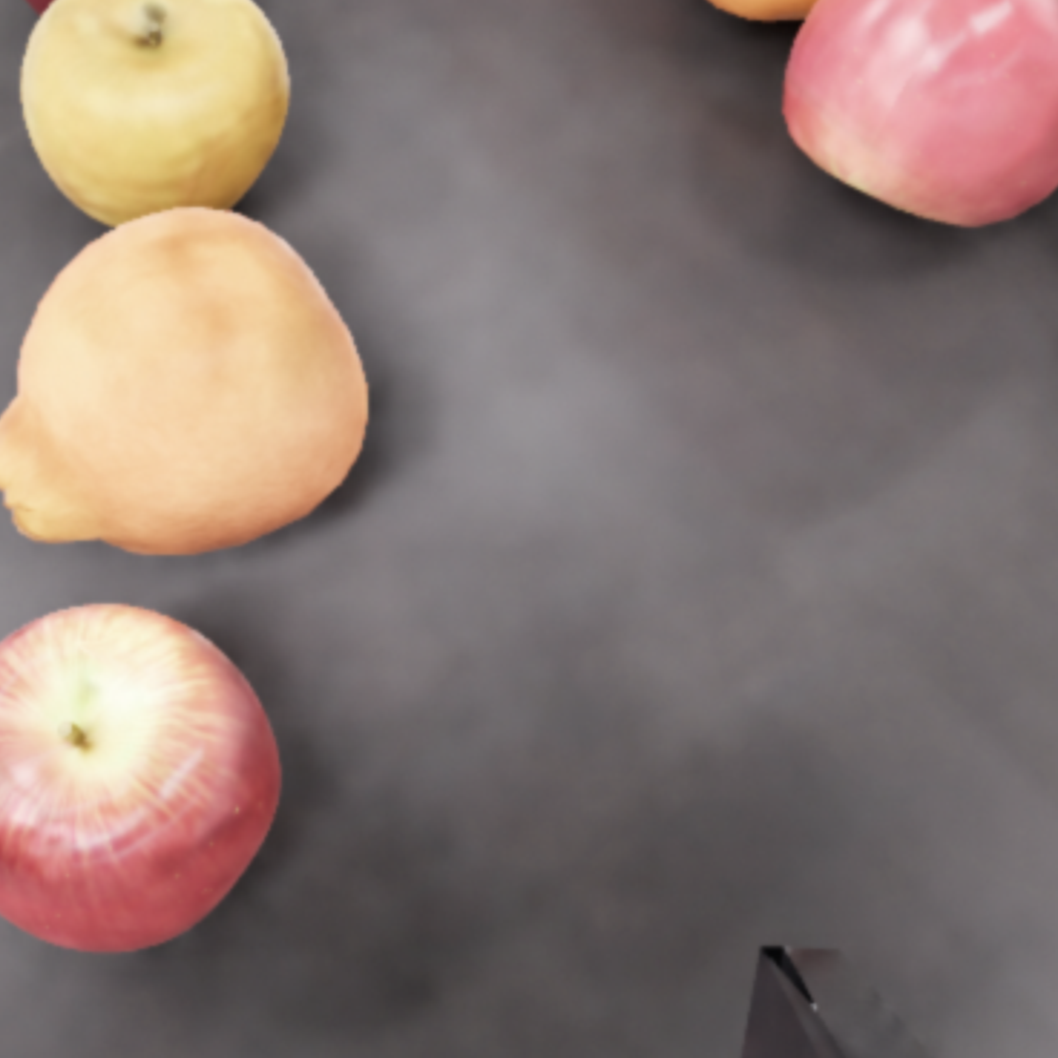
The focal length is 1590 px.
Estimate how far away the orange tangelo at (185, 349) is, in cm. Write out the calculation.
True span ≈ 9.3 cm
Edges: (161, 554), (203, 207)
Apparent span = sqrt((203 - 161)^2 + (554 - 207)^2) = 350 px
Distance = focal length * true span / apparent span = 1590 * 9.3 / 350 = 42.2 cm
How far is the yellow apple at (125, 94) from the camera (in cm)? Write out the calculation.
True span ≈ 8.2 cm
Edges: (23, 108), (287, 72)
Apparent span = sqrt((287 - 23)^2 + (108 - 72)^2) = 266 px
Distance = focal length * true span / apparent span = 1590 * 8.2 / 266 = 49.0 cm
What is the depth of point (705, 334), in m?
0.516
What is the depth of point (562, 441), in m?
0.489
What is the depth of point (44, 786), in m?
0.343
